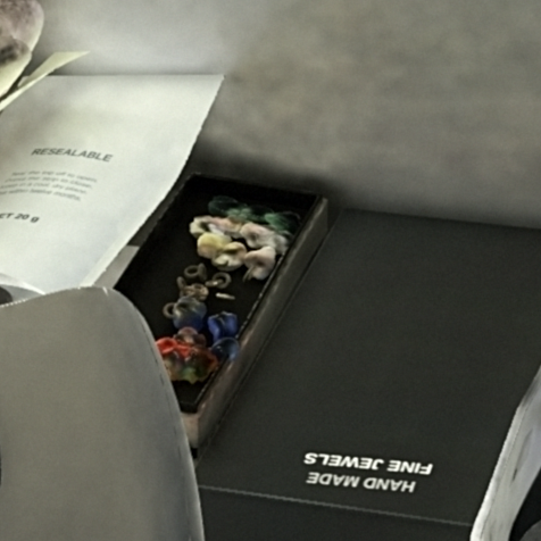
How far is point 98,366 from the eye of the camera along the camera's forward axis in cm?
39.1

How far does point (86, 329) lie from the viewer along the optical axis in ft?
1.303

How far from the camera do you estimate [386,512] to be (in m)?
0.806

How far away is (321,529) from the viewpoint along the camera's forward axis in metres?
0.817

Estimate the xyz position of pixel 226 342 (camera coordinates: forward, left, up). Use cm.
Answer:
(85.8, 1.6, -2.6)

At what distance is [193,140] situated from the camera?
0.910 metres

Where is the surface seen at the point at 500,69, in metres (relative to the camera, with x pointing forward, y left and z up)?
(0.895, -0.089, 0.077)

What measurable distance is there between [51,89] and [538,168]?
0.658 feet

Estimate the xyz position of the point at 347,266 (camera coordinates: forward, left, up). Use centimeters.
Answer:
(92.2, -3.0, 0.2)

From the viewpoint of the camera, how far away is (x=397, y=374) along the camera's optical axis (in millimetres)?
866

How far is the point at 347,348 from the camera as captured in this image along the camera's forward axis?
880mm

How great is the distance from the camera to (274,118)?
0.940m

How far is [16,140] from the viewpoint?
0.926m
